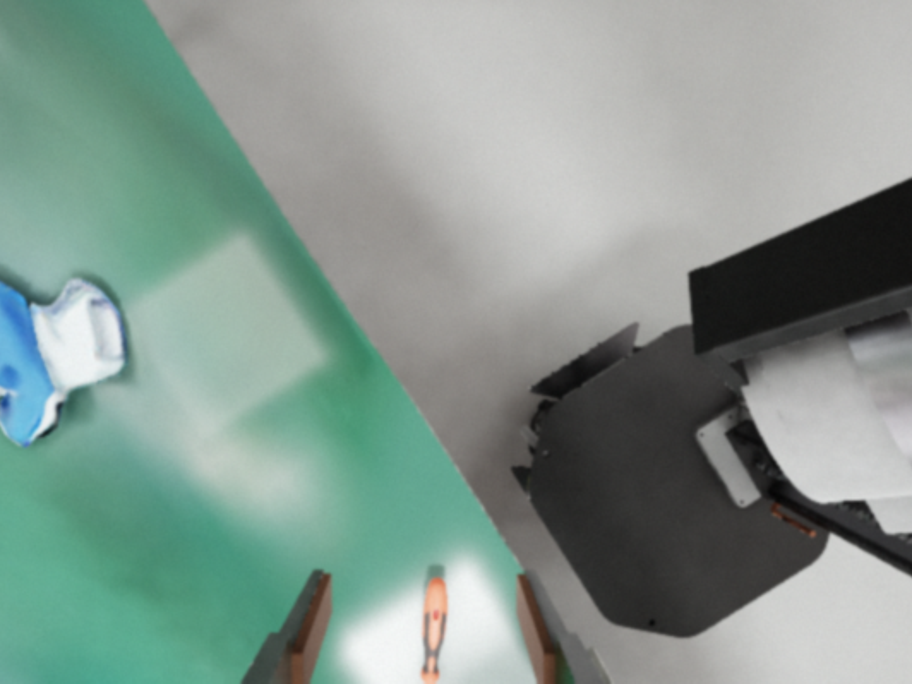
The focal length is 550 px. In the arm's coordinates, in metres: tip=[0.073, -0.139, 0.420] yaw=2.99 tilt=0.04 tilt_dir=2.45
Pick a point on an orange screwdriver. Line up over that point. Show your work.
Orange screwdriver: at (436, 600)
Going straight down, the gripper lands at: (413, 405)
Gap right in the image: about 0.021 m
Gap up in the image: about -0.190 m
Image right, in the arm's axes = (cos(yaw), sin(yaw)) = (cos(2.99), sin(2.99)) = (-0.989, 0.151)
Image up, in the arm's axes = (-sin(yaw), cos(yaw)) = (-0.151, -0.989)
Move = gap right * image right + gap up * image up = 0.021 * (-0.989, 0.151) + (-0.190) * (-0.151, -0.989) = (0.008, 0.191) m
Target = tip + move = (0.073, -0.139) + (0.008, 0.191) = (0.081, 0.052) m
Distance to move = sqrt(0.008^2 + 0.191^2) = 0.191 m
Lined up already (within 0.02 m)? 0.191 >= 0.02, so no
